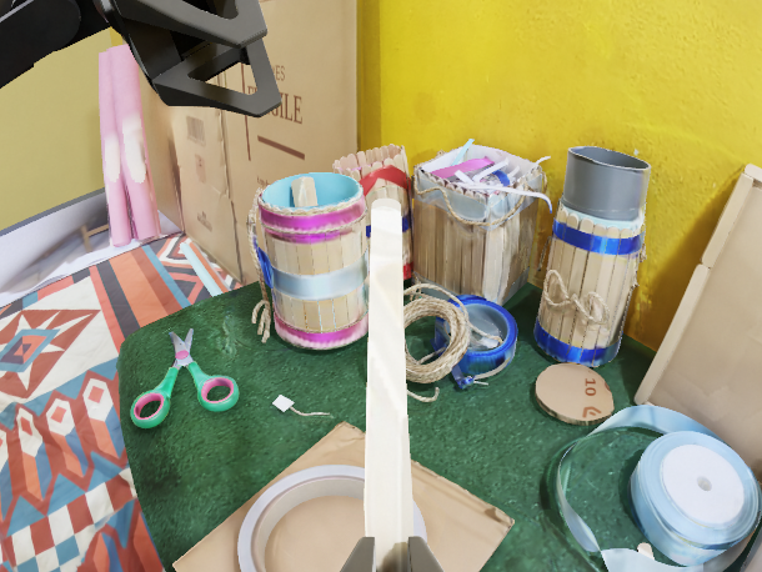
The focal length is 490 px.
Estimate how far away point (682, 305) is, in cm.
28.8
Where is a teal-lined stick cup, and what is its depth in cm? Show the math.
Pixel: (331, 274)
Endpoints: (254, 263), (368, 259)
Span in the image = sqrt((368 - 254)^2 + (263 - 259)^2) = 114 px
Real span: about 8.5 cm
Distance from the camera = focal length * real span / span in the image = 490 * 8.5 / 114 = 36.5 cm
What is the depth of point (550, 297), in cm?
34.9
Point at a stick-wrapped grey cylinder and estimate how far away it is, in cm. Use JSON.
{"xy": [595, 209], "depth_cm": 29.5}
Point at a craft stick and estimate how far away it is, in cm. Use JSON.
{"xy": [385, 425], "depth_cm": 11.7}
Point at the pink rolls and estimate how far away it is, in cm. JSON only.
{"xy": [131, 164], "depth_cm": 115.1}
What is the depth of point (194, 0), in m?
0.212
